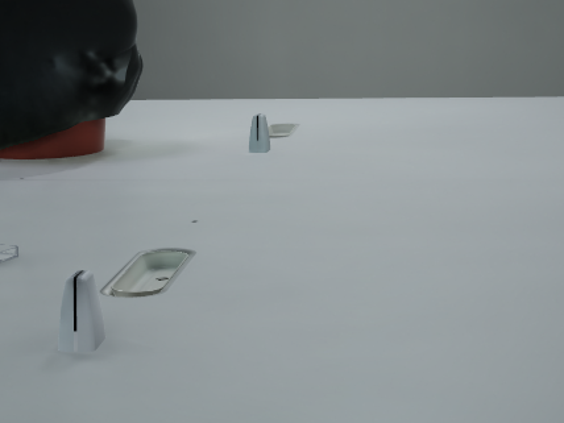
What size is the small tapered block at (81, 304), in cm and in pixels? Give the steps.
Actual span ≈ 6.7 cm
Endpoints: (81, 270), (81, 351)
Span in the image = 351 − 270 = 81 px
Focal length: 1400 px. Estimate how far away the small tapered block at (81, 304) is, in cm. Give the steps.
Distance = focal length × actual span / span in the image = 1400 × 6.7 / 81 = 115.8 cm
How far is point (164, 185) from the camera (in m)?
1.981
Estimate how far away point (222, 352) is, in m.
1.117
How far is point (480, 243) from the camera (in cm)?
152.8
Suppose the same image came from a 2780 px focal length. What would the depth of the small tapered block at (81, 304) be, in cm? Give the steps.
Distance = focal length × actual span / span in the image = 2780 × 6.7 / 81 = 230.0 cm
